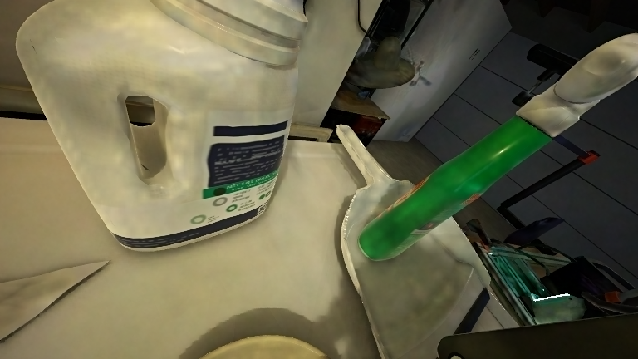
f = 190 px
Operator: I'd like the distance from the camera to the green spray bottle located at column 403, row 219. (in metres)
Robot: 0.211
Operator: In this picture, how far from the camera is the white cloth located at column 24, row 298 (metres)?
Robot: 0.117
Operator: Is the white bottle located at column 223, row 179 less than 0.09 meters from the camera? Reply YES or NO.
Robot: NO
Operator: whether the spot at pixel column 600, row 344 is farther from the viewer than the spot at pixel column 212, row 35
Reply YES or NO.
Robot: NO
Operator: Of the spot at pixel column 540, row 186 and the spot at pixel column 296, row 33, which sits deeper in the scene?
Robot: spot at pixel column 540, row 186
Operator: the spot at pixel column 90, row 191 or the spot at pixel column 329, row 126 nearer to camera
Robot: spot at pixel column 90, row 191
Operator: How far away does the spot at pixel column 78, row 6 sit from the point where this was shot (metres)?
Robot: 0.070
